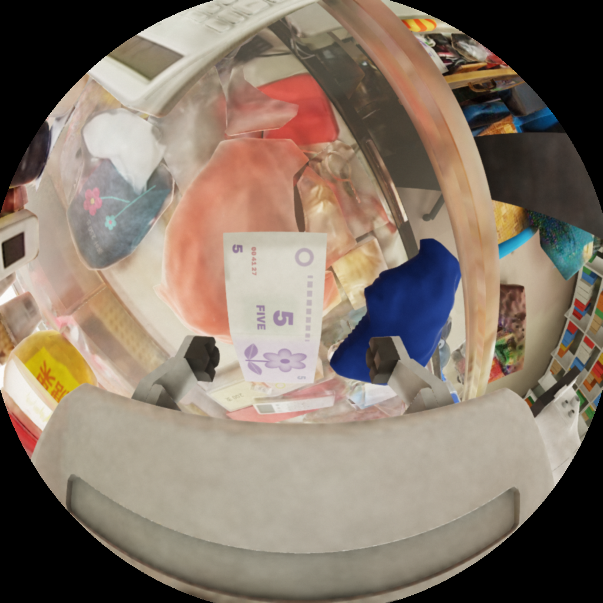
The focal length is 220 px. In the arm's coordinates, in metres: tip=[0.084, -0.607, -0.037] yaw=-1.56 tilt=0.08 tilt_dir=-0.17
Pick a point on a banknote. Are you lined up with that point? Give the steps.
Banknote: pixel (292, 292)
Spot straight below the gripper: (292, 307)
Offset right in the image ~ 0.000 m
Offset up in the image ~ 0.010 m
Image right, in the arm's axes = (cos(yaw), sin(yaw)) = (cos(-1.56), sin(-1.56)) = (0.011, -1.000)
Image up, in the arm's axes = (-sin(yaw), cos(yaw)) = (1.000, 0.011)
Move = offset right * image right + offset up * image up = 0.000 * (0.011, -1.000) + 0.010 * (1.000, 0.011) = (0.010, 0.000) m
Target = tip + move = (0.084, -0.607) + (0.010, 0.000) = (0.094, -0.607) m
Distance to move = sqrt(0.010**2 + 0.000**2) = 0.010 m
Lined up (within 0.02 m)? 0.010 < 0.02, so yes
